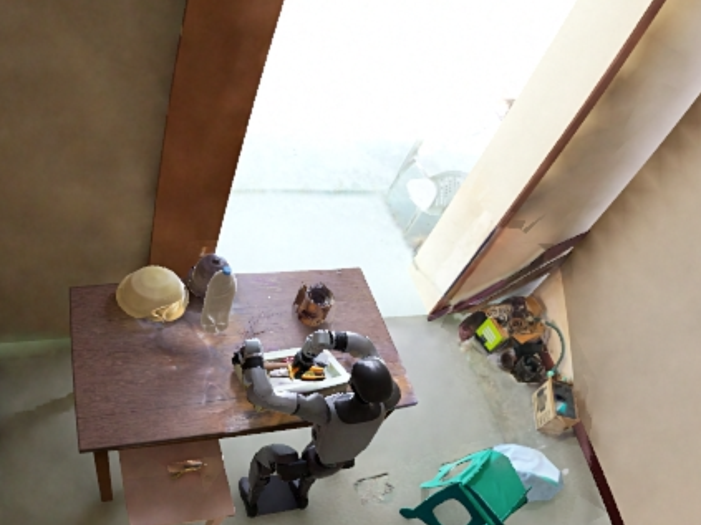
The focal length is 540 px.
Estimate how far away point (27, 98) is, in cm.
151.9
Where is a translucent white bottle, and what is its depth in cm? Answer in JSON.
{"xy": [217, 303], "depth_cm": 188.2}
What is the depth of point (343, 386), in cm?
202.8
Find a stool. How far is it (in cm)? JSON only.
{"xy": [166, 497], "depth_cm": 187.2}
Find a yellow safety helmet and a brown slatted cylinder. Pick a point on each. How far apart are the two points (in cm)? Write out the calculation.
Yellow safety helmet: pixel (156, 293), depth ≈ 190.8 cm
Brown slatted cylinder: pixel (309, 307), depth ≈ 210.2 cm
Offset across the image ≈ 55.8 cm
Depth offset = 210.2 − 190.8 = 19.4 cm
Straight-line distance = √(offset across the image² + depth offset²) = √(55.8² + 19.4²) = 59.1 cm
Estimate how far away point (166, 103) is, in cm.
171.3
